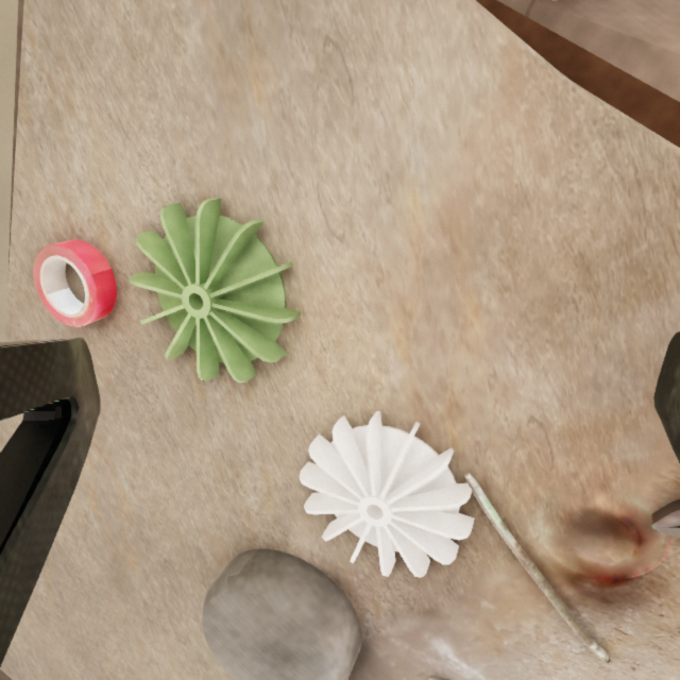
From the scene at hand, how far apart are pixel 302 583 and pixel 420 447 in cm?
13.5

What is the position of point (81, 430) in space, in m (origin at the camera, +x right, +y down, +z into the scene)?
(-0.040, 0.014, 0.081)

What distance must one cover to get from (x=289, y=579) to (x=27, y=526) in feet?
1.012

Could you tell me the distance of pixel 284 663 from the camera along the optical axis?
350mm

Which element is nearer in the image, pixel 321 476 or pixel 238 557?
pixel 321 476

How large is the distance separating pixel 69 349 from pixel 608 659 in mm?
334

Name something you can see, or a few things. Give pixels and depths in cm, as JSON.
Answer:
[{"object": "red tape roll", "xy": [80, 258], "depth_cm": 32.4}, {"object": "long thin rod", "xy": [522, 556], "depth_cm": 28.6}, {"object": "green impeller", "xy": [214, 299], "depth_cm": 29.3}, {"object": "white impeller", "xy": [363, 473], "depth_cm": 29.9}]

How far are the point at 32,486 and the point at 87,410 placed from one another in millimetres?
15

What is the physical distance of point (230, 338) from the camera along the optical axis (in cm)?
30.9

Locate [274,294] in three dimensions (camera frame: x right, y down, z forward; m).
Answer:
(-0.037, -0.026, 0.294)

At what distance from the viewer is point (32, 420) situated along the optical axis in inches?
3.08

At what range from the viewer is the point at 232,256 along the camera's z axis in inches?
11.19

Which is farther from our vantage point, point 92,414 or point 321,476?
point 321,476

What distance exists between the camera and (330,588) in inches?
13.85

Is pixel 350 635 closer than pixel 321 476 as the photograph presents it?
No

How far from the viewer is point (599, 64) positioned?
231 mm

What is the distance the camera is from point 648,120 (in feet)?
0.758

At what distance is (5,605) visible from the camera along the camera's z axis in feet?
0.210
